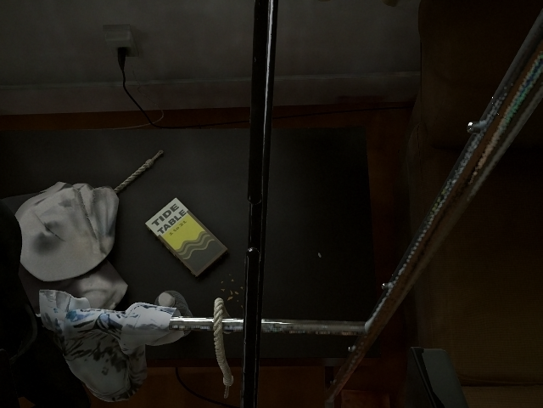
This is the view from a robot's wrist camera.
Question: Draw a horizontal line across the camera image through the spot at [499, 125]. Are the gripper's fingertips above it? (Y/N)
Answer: N

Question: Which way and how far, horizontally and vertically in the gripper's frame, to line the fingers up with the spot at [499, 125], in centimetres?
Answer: 15.4 cm right, 2.8 cm down

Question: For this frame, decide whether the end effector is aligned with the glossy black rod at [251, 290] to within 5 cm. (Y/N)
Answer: N

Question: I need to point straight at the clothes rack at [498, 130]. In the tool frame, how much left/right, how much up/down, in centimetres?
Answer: 15.5 cm right, 3.2 cm down

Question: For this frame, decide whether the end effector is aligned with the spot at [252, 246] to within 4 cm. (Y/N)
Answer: N

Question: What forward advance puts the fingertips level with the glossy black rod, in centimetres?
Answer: approx. 12.9 cm

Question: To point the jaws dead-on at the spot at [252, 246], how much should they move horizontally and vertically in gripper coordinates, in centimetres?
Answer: 0.4 cm right, 5.7 cm down

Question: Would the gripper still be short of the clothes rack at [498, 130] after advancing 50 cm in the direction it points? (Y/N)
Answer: N

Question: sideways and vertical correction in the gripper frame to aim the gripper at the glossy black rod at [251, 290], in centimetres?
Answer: 0.4 cm right, 6.9 cm down

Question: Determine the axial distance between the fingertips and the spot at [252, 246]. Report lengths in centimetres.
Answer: approx. 14.9 cm

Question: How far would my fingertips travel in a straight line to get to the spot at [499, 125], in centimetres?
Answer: approx. 29.5 cm

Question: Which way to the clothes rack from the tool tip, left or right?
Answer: right

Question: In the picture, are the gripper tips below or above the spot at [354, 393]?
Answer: above

